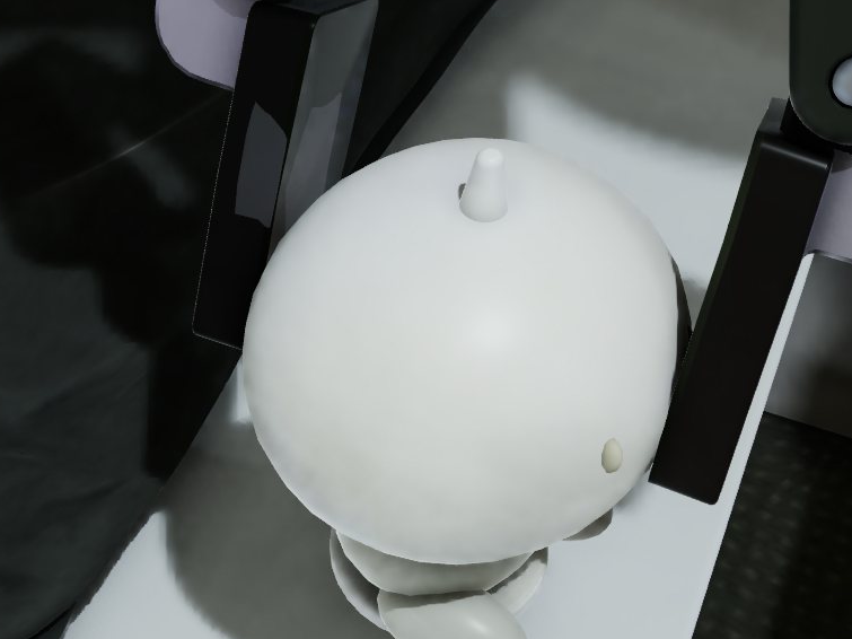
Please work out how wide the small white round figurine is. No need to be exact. About 0.04 m
